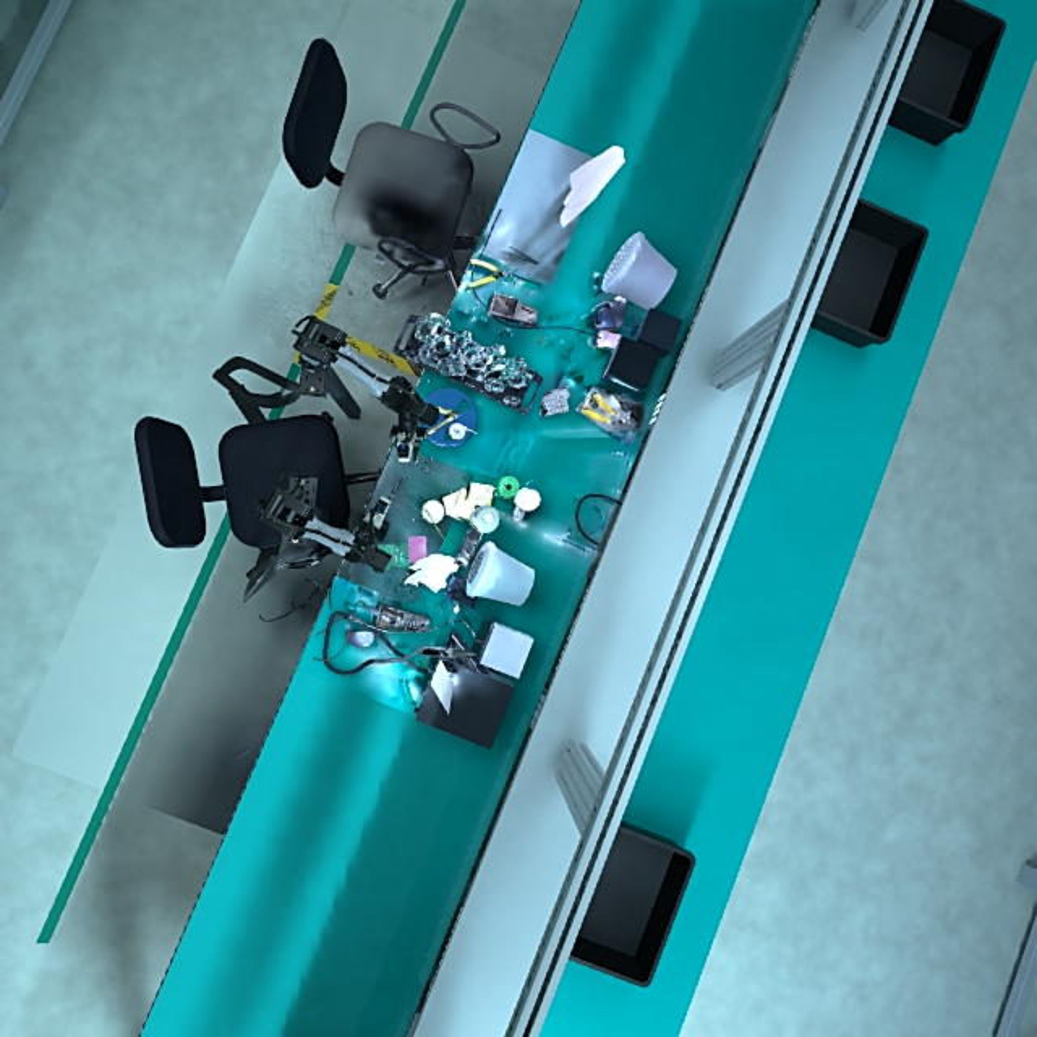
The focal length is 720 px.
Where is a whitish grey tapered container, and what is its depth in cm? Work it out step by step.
Pixel: (485, 582)
Edges: (470, 570), (521, 604)
Span in pixels = √((521 - 470)² + (604 - 570)²) = 61 px
True span ≈ 18.2 cm
Depth = focal length × true span / span in pixels = 720 × 18.2 / 61 = 214.8 cm
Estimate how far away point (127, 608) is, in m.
2.934
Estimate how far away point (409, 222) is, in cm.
262.2
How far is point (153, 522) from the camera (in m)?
2.064
